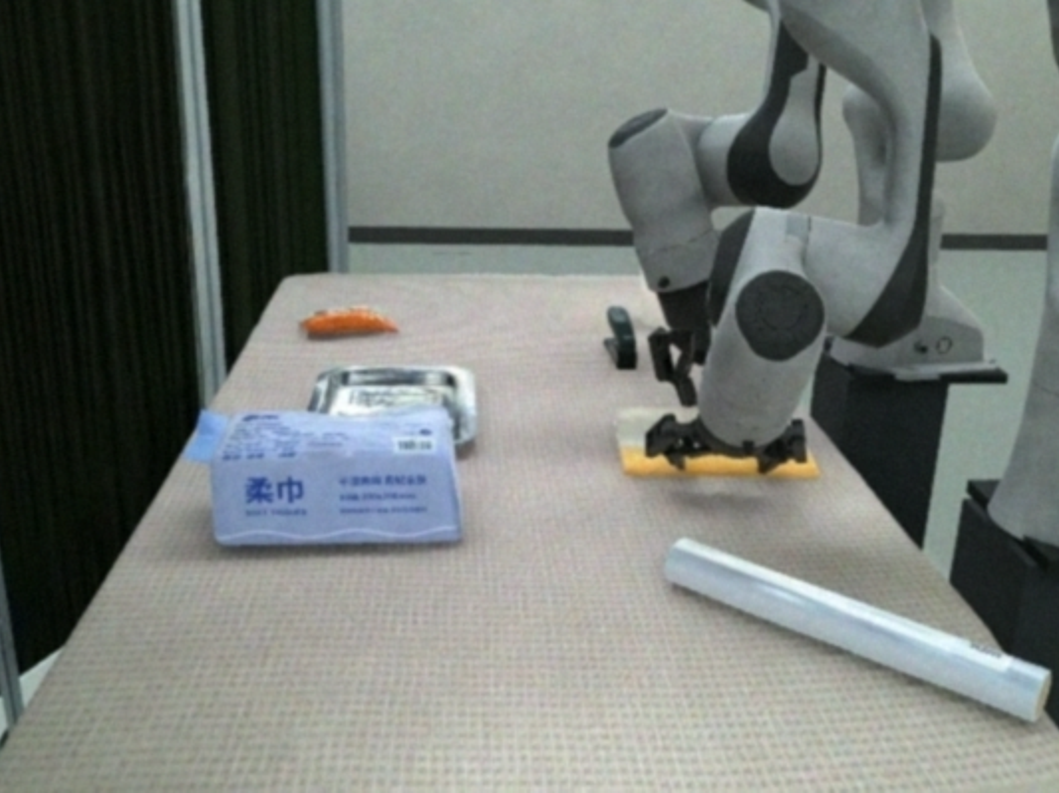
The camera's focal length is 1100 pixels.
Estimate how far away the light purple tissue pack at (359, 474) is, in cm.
93.5
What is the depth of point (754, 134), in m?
1.09
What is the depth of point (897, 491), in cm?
153.1
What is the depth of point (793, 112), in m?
1.10
